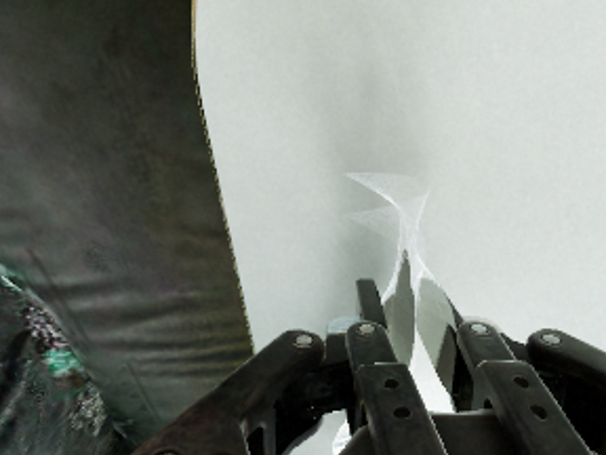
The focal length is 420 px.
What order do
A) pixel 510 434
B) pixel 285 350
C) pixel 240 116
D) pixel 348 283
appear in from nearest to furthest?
1. pixel 510 434
2. pixel 285 350
3. pixel 240 116
4. pixel 348 283

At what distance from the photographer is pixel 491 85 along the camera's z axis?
0.126 metres

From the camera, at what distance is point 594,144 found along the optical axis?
0.451 ft

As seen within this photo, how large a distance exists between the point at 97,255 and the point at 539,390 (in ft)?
1.575

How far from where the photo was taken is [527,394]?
0.086m

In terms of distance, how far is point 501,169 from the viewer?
145mm

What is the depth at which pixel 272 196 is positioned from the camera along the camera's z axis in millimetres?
157

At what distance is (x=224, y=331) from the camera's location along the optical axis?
57.1 centimetres

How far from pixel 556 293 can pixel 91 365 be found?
0.628 meters

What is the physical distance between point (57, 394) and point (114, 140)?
1.319ft

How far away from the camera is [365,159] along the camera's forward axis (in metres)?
0.145

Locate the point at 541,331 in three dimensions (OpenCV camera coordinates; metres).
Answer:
(0.069, 0.030, 0.117)

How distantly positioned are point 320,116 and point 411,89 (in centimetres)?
2.9

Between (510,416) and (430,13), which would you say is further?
(430,13)

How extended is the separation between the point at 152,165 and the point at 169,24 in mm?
130

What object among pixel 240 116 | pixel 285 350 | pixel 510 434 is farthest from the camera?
pixel 240 116

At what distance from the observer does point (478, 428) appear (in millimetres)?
87

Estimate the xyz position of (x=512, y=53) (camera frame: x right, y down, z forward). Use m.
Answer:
(0.062, -0.051, 0.119)

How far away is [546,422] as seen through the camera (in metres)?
0.079

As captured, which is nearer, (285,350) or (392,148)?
(285,350)

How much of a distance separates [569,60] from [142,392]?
2.350ft

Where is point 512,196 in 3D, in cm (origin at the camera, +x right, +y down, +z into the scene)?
(7.9, -1.1, 15.3)
